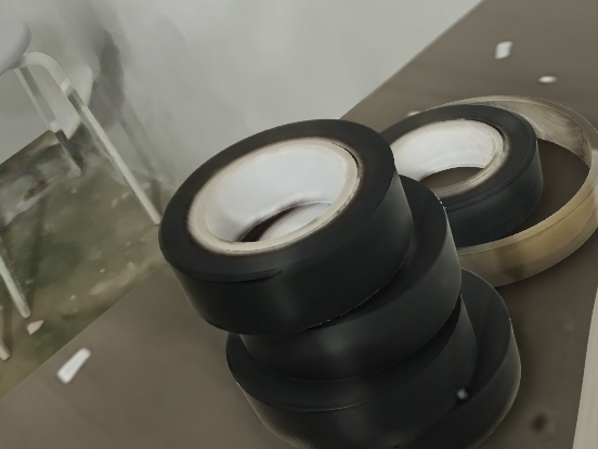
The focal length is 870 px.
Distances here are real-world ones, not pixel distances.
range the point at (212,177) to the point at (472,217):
4 inches
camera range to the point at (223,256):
8 inches
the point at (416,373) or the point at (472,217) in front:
the point at (416,373)
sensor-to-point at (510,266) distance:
10 inches
